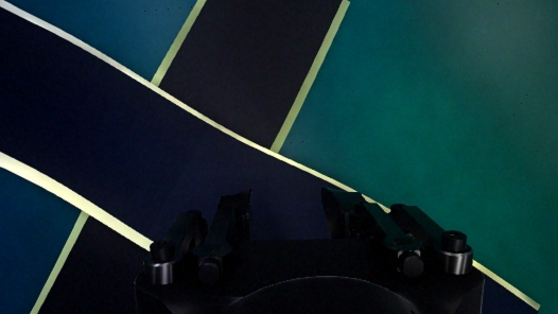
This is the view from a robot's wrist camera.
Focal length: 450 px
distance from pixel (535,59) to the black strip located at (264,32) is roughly 16.8 cm
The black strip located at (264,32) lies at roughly 27.8 cm from the camera.
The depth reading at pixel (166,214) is 26.8 cm.
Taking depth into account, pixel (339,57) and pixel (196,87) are 9.0 cm apart.
